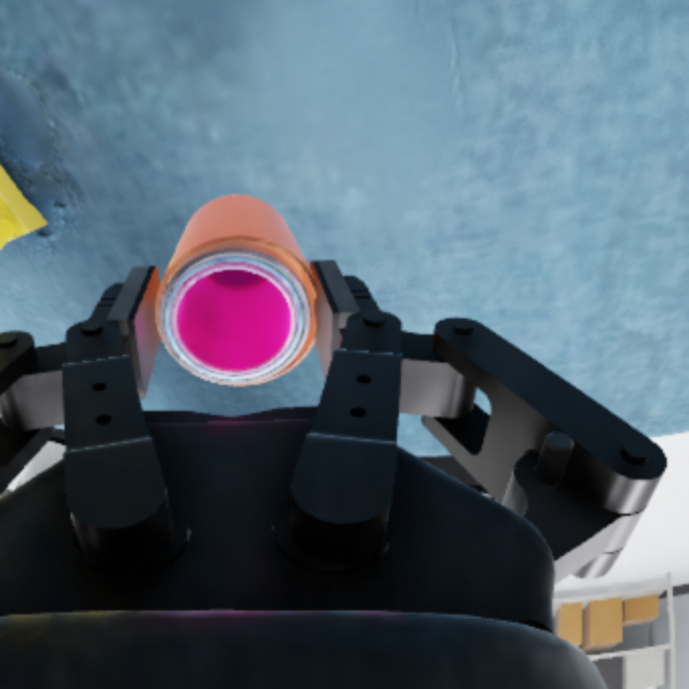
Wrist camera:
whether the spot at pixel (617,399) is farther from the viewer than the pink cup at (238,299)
yes
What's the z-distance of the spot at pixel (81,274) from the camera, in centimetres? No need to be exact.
roughly 37 centimetres
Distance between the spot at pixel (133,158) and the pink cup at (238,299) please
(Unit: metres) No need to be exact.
roughly 0.17 metres
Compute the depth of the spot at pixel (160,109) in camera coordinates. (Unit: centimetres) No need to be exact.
roughly 26 centimetres
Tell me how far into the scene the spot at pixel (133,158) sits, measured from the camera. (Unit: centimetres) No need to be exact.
roughly 28 centimetres
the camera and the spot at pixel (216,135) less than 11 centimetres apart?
no
